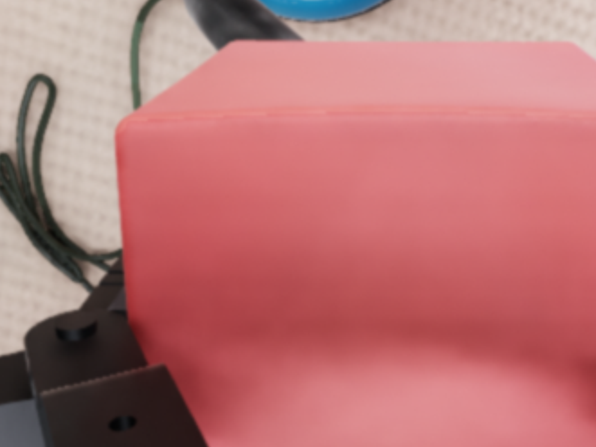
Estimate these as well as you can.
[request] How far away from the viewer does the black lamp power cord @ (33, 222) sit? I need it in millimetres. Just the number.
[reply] 523
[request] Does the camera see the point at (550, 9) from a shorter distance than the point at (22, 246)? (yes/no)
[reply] yes
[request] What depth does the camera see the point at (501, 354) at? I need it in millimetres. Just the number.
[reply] 113
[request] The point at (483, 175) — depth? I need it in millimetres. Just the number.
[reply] 106
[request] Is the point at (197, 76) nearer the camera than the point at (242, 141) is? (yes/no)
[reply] no
